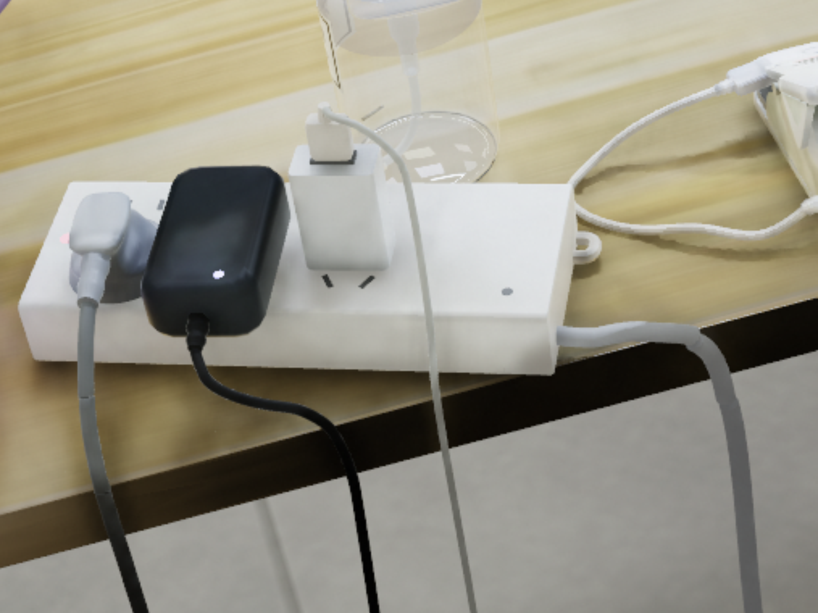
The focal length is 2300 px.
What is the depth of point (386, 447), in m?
0.78
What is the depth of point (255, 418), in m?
0.78
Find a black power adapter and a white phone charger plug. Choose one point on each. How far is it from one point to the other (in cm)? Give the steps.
Black power adapter: pixel (202, 242), depth ≈ 76.1 cm
White phone charger plug: pixel (325, 171), depth ≈ 75.8 cm
Offset in the image plane ≈ 4.7 cm
Depth offset = 76.1 − 75.8 = 0.3 cm
Total distance = √(offset in the image plane² + depth offset²) = √(4.7² + 0.3²) = 4.7 cm
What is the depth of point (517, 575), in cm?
169.0
